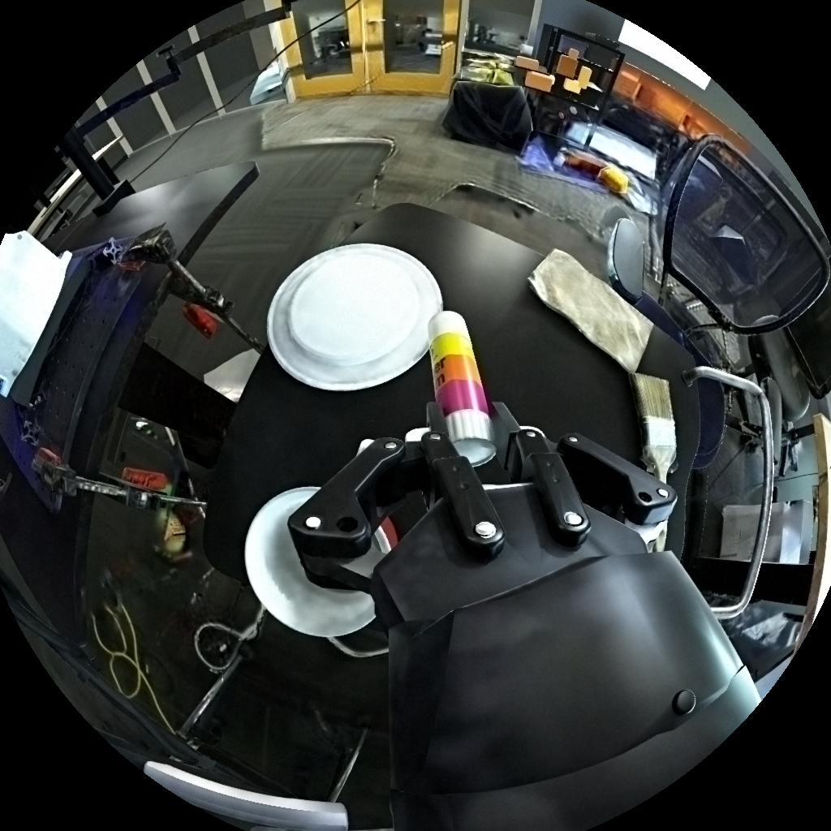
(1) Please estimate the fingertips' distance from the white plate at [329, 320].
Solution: 193 mm
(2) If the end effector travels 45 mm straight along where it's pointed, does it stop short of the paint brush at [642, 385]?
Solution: Yes
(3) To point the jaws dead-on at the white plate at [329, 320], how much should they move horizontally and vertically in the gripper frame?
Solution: Left 107 mm, up 37 mm
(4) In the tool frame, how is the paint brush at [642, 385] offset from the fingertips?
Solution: Right 231 mm, down 14 mm, forward 102 mm
